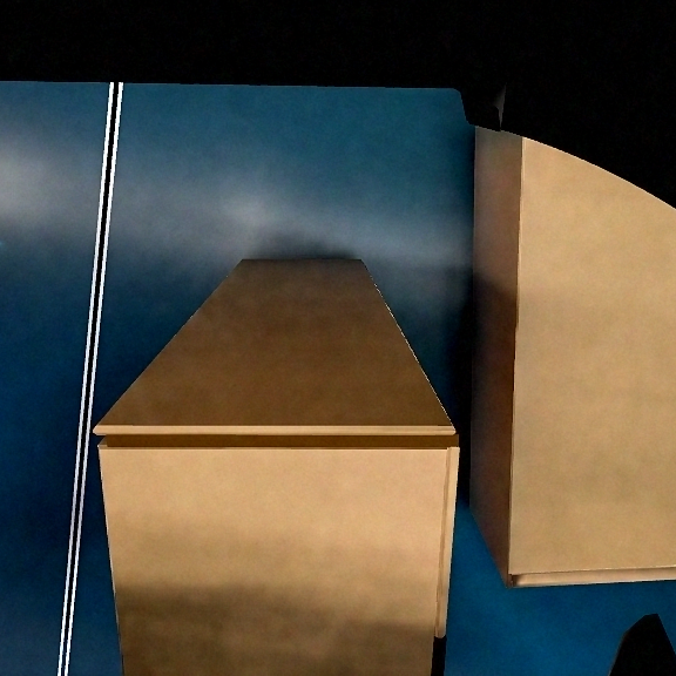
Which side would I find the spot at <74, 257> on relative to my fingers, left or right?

left

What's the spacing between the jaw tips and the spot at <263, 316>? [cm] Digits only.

7.0

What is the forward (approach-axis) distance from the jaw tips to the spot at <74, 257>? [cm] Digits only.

15.7

